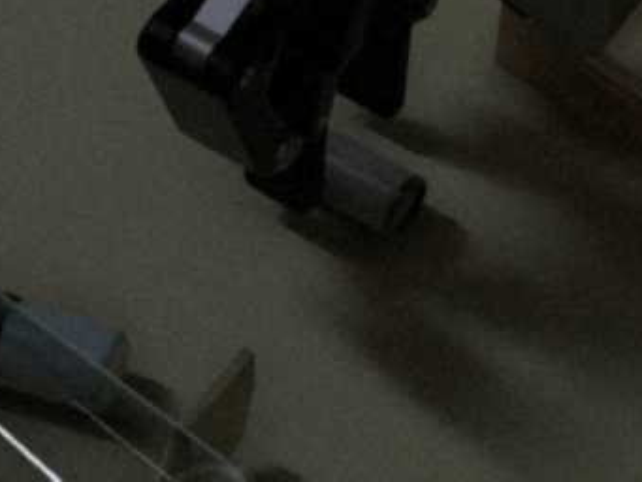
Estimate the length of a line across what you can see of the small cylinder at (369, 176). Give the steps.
Actual size ≈ 1.8 cm
Edge pixels: (349, 214), (380, 156)
Size in pixels = sqrt((380 - 349)^2 + (214 - 156)^2) = 66 px
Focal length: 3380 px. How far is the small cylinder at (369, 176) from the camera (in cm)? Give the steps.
Distance = focal length * actual size / size in pixels = 3380 * 1.8 / 66 = 92.2 cm
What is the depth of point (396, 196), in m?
0.894
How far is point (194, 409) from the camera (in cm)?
81.0
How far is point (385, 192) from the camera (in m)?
0.895
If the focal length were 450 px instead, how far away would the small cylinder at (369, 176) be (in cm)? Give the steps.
Distance = focal length * actual size / size in pixels = 450 * 1.8 / 66 = 12.3 cm
